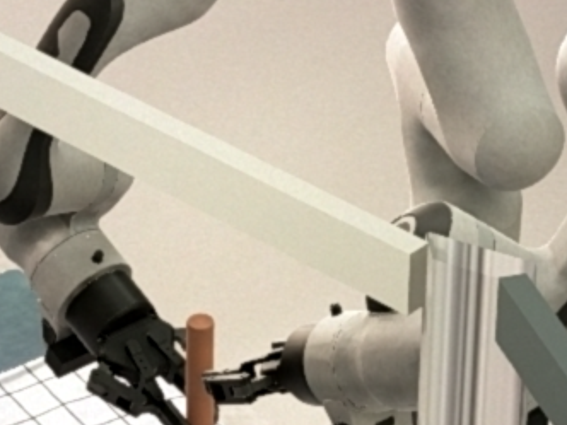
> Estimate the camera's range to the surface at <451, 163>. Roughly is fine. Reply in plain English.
Its depth is about 10 ft.
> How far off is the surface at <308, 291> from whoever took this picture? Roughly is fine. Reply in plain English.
The surface at <308, 291> sits about 15 ft away.
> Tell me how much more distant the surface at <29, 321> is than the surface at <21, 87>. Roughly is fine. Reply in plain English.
About 6 ft.
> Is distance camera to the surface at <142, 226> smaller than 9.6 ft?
No
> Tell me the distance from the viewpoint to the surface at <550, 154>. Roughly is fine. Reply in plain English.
Its depth is about 10 ft.
